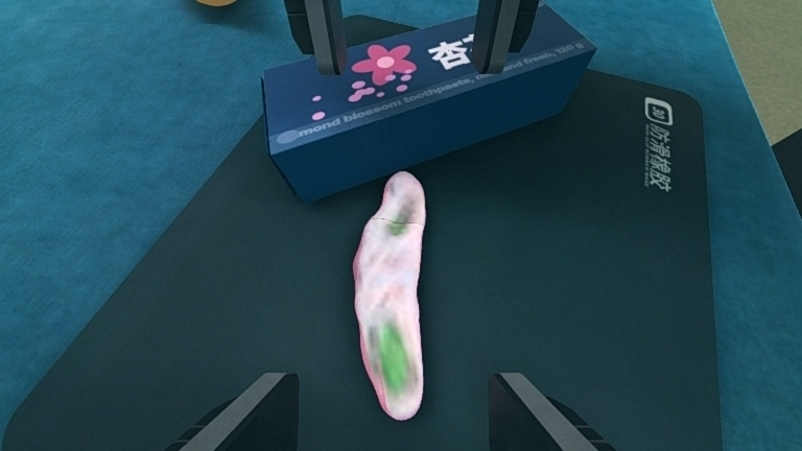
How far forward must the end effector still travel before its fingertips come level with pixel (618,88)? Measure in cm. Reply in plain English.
Along the tool axis, pixel (618,88) sits beyond the tool tip by 11.0 cm.
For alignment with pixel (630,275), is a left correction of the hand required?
no
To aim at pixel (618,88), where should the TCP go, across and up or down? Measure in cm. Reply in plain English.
The planar move that aligns the end effector with pixel (618,88) is 14.2 cm to the right and 14.2 cm up.
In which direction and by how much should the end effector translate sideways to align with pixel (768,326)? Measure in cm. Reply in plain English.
The side offset from the fingertips to pixel (768,326) works out to 16.1 cm to the right.
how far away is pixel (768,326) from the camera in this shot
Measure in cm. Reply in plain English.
The z-distance from the camera to pixel (768,326) is 12.5 cm.
